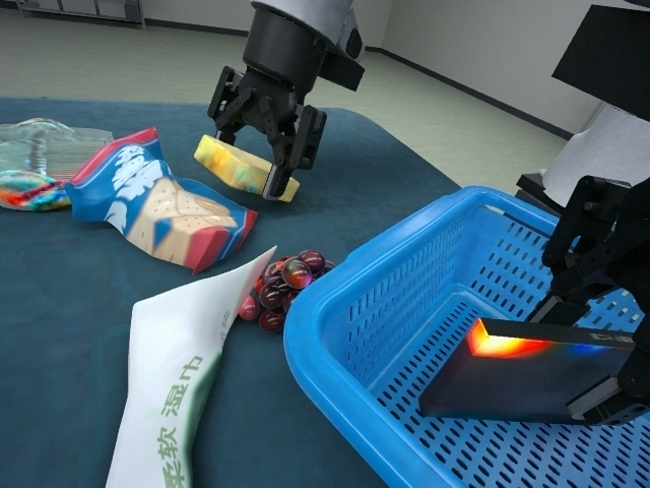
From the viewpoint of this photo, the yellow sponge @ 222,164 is 31.9 centimetres away.
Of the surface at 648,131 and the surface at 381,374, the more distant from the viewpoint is the surface at 648,131.
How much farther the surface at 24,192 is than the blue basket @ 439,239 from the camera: 5.0 centimetres.
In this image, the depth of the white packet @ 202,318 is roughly 22.3 centimetres.
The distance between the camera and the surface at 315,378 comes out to 13.0 centimetres.
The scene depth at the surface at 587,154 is 48.3 centimetres.
